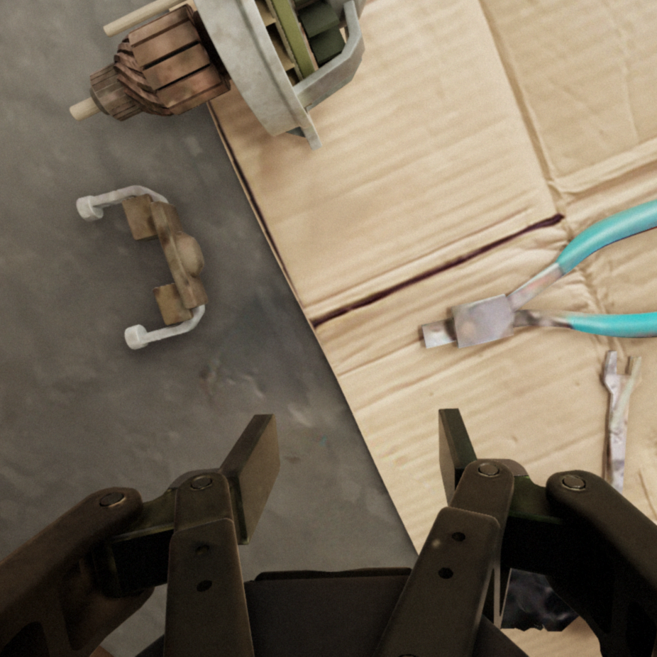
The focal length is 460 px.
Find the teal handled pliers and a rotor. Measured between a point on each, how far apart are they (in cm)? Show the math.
Teal handled pliers: pixel (462, 321), depth ≈ 30.2 cm
Rotor: pixel (159, 52), depth ≈ 21.8 cm
Offset in the image plane ≈ 20.3 cm
Depth offset = 30.2 − 21.8 = 8.4 cm
Straight-line distance = √(offset in the image plane² + depth offset²) = √(20.3² + 8.4²) = 22.0 cm
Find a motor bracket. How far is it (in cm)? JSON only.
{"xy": [135, 203], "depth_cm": 28.3}
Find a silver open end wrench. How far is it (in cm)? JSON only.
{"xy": [618, 422], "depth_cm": 31.6}
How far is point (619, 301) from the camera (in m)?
0.31
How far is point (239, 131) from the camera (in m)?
0.29
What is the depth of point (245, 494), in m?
0.12
